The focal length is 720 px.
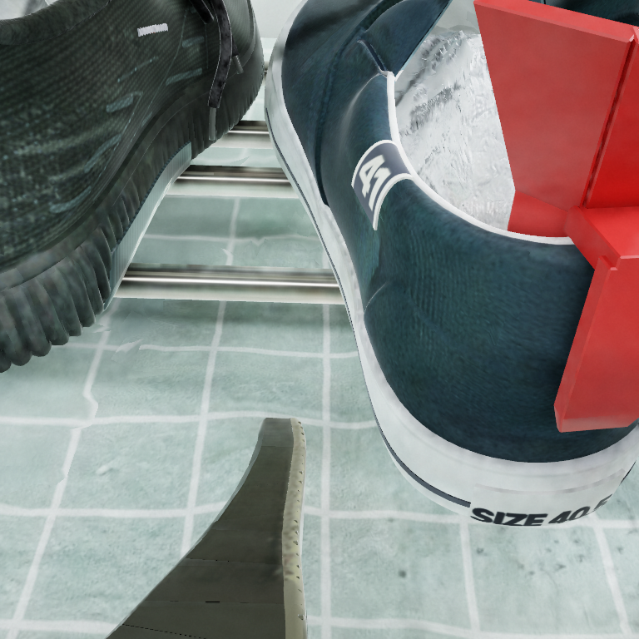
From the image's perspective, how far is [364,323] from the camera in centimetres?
17.7

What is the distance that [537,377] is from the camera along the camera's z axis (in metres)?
0.134

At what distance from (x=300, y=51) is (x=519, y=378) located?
170 mm

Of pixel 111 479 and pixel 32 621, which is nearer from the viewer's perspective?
pixel 32 621

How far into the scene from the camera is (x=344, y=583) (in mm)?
225

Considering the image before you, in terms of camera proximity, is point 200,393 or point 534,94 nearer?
point 534,94

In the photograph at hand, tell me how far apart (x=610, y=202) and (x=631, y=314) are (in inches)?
0.75

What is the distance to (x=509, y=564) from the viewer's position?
0.237 metres

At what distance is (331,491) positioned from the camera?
0.828 ft

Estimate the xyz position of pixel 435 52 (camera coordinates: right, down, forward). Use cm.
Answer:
(3.7, -8.6, 23.0)

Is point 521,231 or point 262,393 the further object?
point 262,393

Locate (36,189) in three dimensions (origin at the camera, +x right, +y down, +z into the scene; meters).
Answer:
(-0.073, -0.033, 0.184)

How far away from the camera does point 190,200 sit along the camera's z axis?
38.7cm

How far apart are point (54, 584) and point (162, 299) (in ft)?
0.452

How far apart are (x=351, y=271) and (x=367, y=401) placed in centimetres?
10.3

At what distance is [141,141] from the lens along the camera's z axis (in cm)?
22.7

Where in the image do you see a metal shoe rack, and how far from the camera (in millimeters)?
(204,275), 229 millimeters

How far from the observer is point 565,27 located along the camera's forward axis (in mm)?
94
